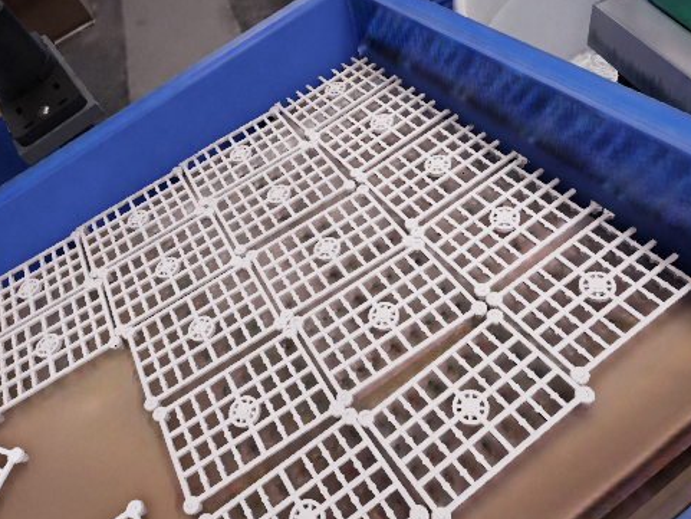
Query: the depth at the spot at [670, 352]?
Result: approx. 24.0 cm
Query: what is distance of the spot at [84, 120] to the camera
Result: approx. 43.7 cm
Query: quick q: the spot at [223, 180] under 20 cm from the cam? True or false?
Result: false
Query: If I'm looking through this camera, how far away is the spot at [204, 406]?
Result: approx. 28.0 cm
